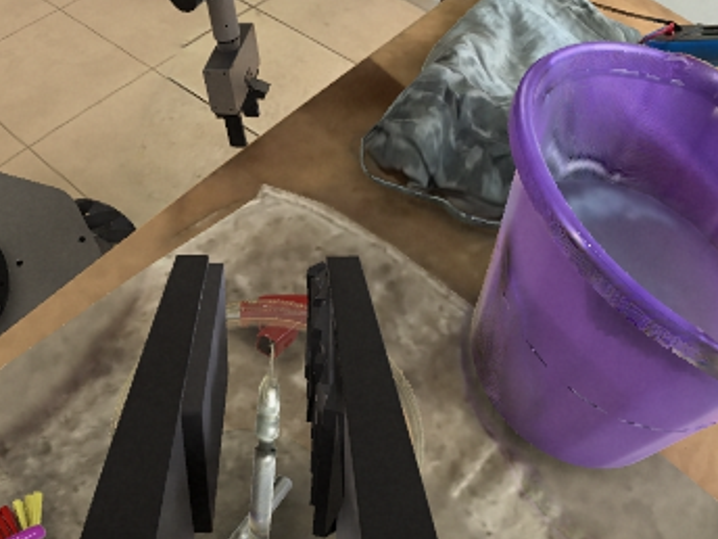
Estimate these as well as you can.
Can you see whether the spot at pixel <445, 293> or the spot at pixel <612, 379> is farther from the camera? Of the spot at pixel <445, 293> and the spot at pixel <612, 379>, the one sitting further away is the spot at pixel <445, 293>.
Find the depth of the purple bucket at <693, 297>. [m] The range from the camera to the purple bucket at <693, 297> is 0.308 m.
Between the spot at pixel <673, 151> and the spot at pixel <65, 105>, how much farther out is the latter? [m] In this image, the spot at pixel <65, 105> is behind the spot at pixel <673, 151> by roughly 1.328 m.
How far from the camera would you say the spot at pixel <97, 143> is? [m] Relative to the camera, the spot at pixel <97, 143> sits at a depth of 1.603 m.
How far does the spot at pixel <700, 138> lie from the point of view of this shot? [m] The spot at pixel <700, 138> is at a depth of 0.319 m.
Give the depth of the spot at pixel <140, 186> relative to the camera. [m] The range from the camera to the spot at pixel <140, 186> is 1.550 m.
